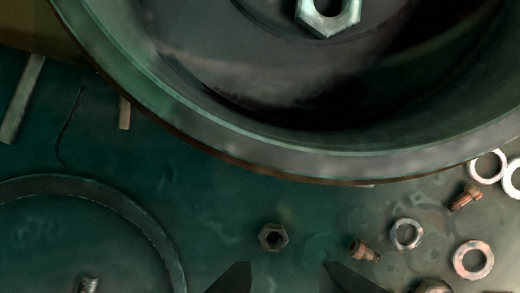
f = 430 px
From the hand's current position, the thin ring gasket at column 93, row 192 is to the left.
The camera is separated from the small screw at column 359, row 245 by 5.3 inches.
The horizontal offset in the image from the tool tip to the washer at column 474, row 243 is 2.6 inches right.
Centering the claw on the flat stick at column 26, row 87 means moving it 3.0 inches left and 1.8 inches up.
